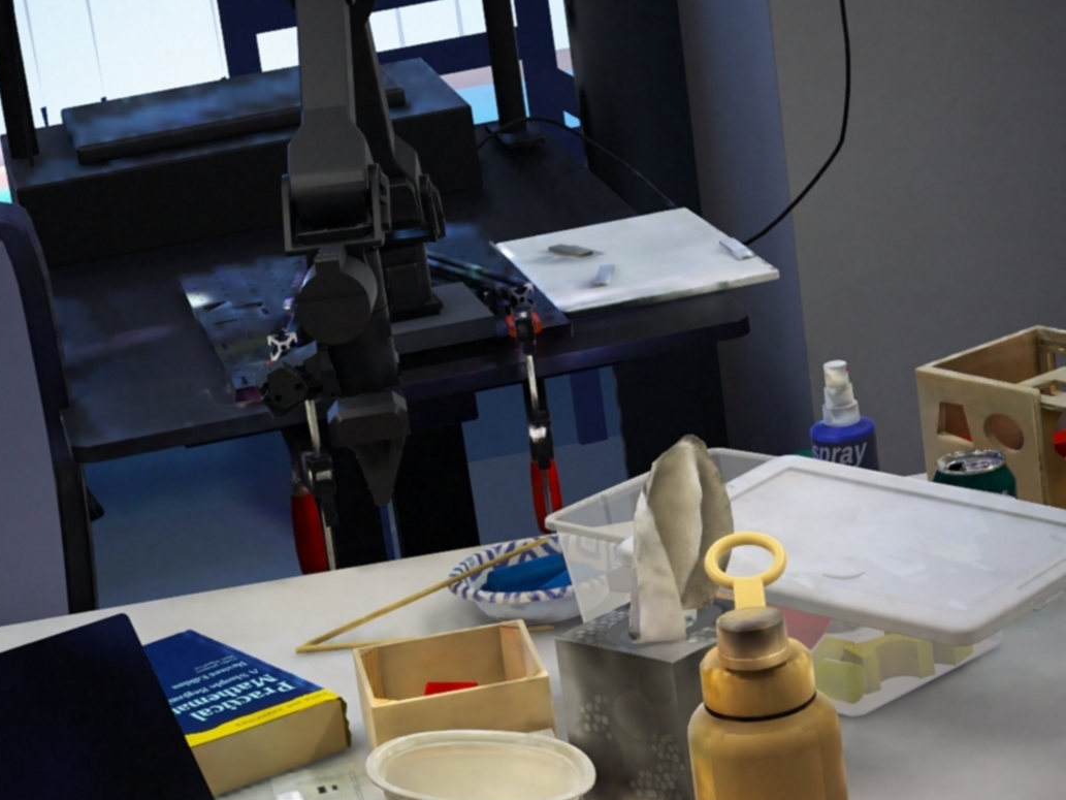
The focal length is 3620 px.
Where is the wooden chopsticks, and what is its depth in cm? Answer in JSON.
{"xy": [434, 587], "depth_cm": 291.8}
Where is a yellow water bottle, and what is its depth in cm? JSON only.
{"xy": [738, 752], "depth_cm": 208.9}
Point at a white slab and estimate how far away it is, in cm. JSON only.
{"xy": [623, 253], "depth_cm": 339.5}
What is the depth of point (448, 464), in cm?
322.0
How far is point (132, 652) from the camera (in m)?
2.487
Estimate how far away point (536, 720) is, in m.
2.624
